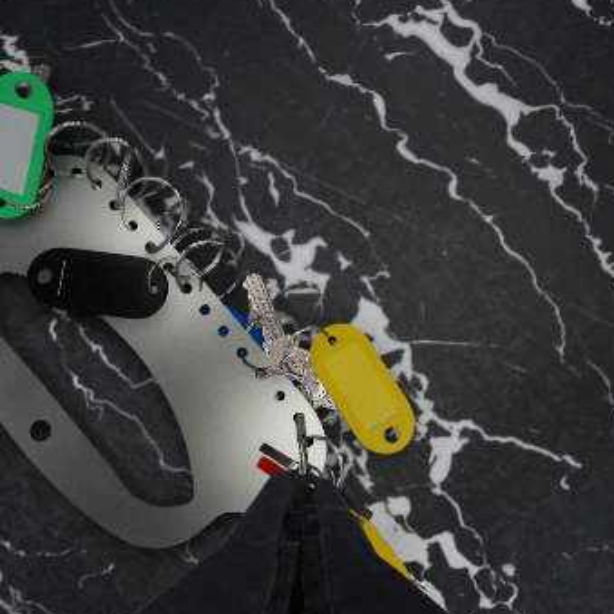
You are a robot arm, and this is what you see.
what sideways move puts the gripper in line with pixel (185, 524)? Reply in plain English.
Roughly 1.9 inches to the left.
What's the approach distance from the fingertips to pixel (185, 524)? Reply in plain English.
Roughly 3.1 inches.
